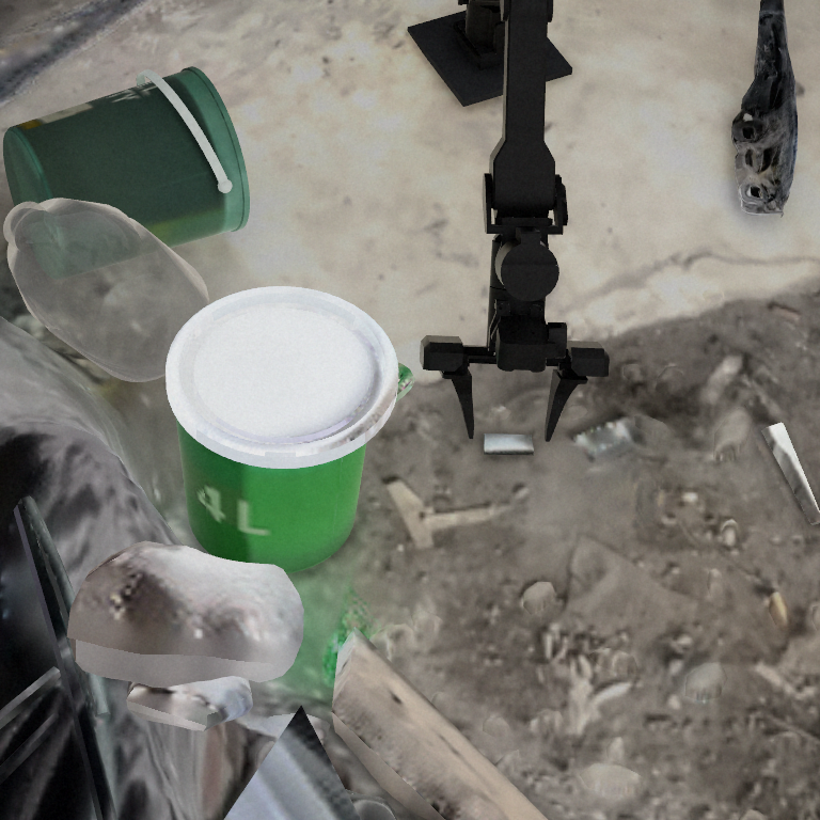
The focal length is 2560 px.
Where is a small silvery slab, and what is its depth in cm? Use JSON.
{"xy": [518, 441], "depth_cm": 260.4}
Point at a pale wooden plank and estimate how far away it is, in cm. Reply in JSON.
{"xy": [377, 720], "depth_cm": 229.1}
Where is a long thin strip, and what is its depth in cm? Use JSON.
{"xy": [783, 452], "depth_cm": 261.9}
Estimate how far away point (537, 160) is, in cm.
252.6
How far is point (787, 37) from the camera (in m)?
2.91
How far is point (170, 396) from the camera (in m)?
2.35
